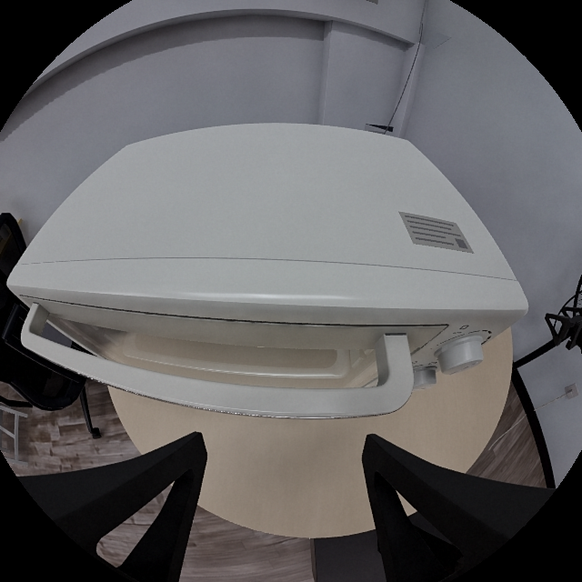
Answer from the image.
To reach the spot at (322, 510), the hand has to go right.
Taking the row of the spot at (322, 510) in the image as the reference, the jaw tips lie above it.
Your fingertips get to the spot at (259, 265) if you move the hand 11 millimetres left, 66 millimetres up and 33 millimetres forward.
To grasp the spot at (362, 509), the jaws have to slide right.
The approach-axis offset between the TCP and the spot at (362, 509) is 114 millimetres.
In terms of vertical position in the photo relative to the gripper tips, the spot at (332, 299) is further up.
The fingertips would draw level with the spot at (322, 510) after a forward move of 118 millimetres.
